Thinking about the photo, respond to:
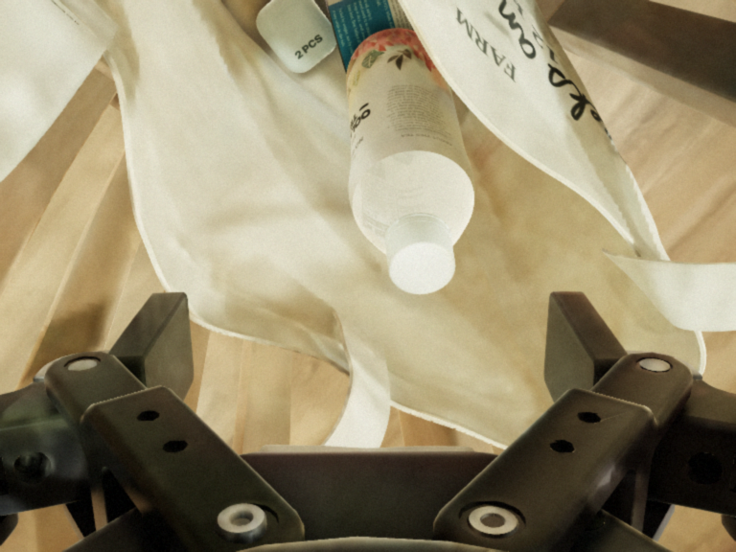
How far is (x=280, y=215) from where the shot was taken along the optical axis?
0.358 m

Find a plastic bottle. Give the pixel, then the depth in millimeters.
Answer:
(399,93), 424 millimeters

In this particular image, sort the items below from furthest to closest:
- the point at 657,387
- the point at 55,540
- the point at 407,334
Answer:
the point at 407,334 > the point at 55,540 > the point at 657,387

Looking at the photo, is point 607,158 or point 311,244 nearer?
point 607,158

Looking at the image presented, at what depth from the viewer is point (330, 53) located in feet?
1.905

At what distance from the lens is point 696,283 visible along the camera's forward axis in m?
0.260

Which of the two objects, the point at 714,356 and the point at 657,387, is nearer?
the point at 657,387

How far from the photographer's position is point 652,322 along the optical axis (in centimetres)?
33.5

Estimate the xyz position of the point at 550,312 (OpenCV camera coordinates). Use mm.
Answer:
(39, 8, 167)

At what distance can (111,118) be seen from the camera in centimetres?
101.5

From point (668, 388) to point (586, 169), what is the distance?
0.176 metres

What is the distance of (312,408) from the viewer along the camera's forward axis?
1264 millimetres

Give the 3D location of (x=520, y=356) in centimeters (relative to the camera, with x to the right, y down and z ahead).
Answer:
(7.3, 3.8, 37.1)

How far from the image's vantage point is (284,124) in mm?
481

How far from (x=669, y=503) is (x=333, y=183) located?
0.342 meters

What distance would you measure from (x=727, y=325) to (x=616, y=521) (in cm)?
19.8

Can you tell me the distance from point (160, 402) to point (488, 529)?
0.048 m

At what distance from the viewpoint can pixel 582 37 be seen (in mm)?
716
